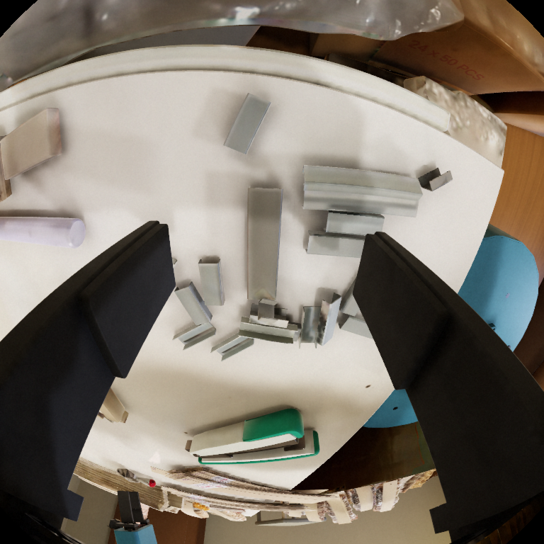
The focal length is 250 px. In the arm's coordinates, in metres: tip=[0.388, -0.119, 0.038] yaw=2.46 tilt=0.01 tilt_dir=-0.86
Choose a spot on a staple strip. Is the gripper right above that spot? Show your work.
Staple strip: at (258, 226)
Spot straight below the gripper: (267, 234)
Offset right in the image ≈ -0.004 m
Offset up in the image ≈ 0.003 m
Image right, in the arm's axes = (cos(yaw), sin(yaw)) = (cos(2.46), sin(2.46)) = (-0.777, 0.630)
Image up, in the arm's axes = (-sin(yaw), cos(yaw)) = (-0.630, -0.777)
Move = offset right * image right + offset up * image up = -0.004 * (-0.777, 0.630) + 0.003 * (-0.630, -0.777) = (0.001, -0.005) m
Goal = tip + move = (0.388, -0.119) + (0.001, -0.005) = (0.389, -0.124) m
Length of the move = sqrt(0.001^2 + (-0.005)^2) = 0.005 m
Lined up (within 0.02 m)? 0.005 < 0.02, so yes
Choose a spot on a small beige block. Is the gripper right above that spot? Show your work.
Small beige block: at (20, 151)
Spot straight below the gripper: (267, 234)
Offset right in the image ≈ -0.129 m
Offset up in the image ≈ 0.048 m
Image right, in the arm's axes = (cos(yaw), sin(yaw)) = (cos(2.46), sin(2.46)) = (-0.777, 0.630)
Image up, in the arm's axes = (-sin(yaw), cos(yaw)) = (-0.630, -0.777)
Move = offset right * image right + offset up * image up = -0.129 * (-0.777, 0.630) + 0.048 * (-0.630, -0.777) = (0.070, -0.119) m
Goal = tip + move = (0.388, -0.119) + (0.070, -0.119) = (0.458, -0.238) m
Length of the move = sqrt(0.070^2 + (-0.119)^2) = 0.138 m
Lined up (within 0.02 m)? 0.138 >= 0.02, so no
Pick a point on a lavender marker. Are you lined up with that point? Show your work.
Lavender marker: at (55, 229)
Spot straight below the gripper: (267, 234)
Offset right in the image ≈ -0.102 m
Offset up in the image ≈ 0.005 m
Image right, in the arm's axes = (cos(yaw), sin(yaw)) = (cos(2.46), sin(2.46)) = (-0.777, 0.630)
Image up, in the arm's axes = (-sin(yaw), cos(yaw)) = (-0.630, -0.777)
Move = offset right * image right + offset up * image up = -0.102 * (-0.777, 0.630) + 0.005 * (-0.630, -0.777) = (0.076, -0.068) m
Goal = tip + move = (0.388, -0.119) + (0.076, -0.068) = (0.464, -0.187) m
Length of the move = sqrt(0.076^2 + (-0.068)^2) = 0.102 m
Lined up (within 0.02 m)? 0.102 >= 0.02, so no
